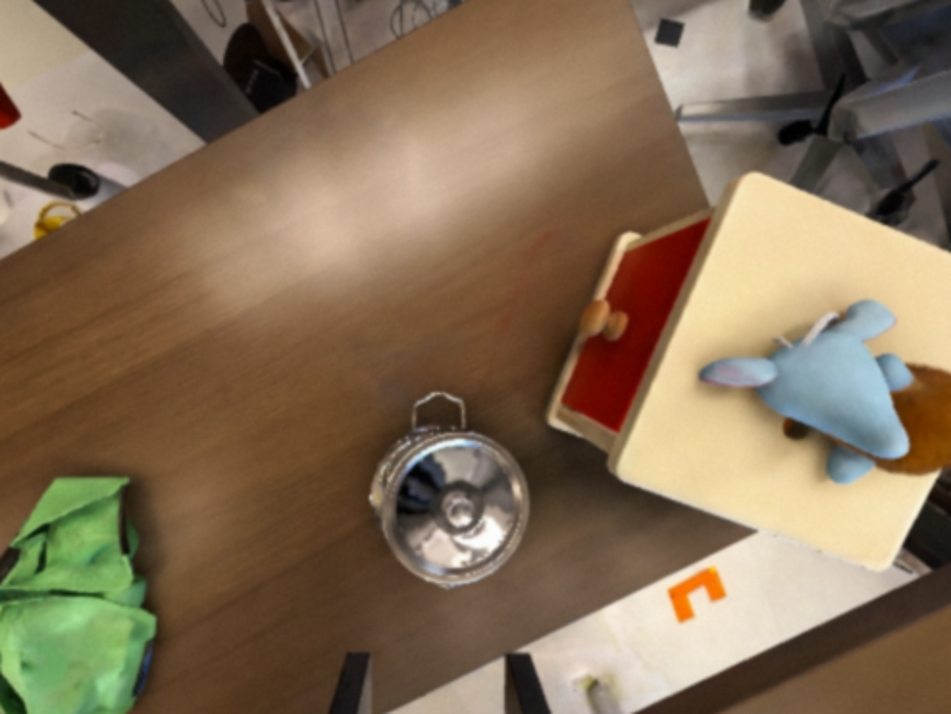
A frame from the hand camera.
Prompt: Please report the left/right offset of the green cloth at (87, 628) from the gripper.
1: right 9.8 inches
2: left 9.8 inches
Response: 2

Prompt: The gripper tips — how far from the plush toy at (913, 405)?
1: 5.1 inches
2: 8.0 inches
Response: 2

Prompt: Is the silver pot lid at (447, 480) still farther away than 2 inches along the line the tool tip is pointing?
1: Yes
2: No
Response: 1

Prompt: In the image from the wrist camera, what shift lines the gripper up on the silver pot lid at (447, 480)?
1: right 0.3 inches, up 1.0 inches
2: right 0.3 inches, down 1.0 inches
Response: 1

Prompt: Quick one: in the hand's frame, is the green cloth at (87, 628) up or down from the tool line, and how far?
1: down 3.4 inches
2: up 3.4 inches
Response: 1

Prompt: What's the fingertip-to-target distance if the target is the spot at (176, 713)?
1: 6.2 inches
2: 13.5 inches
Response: 2

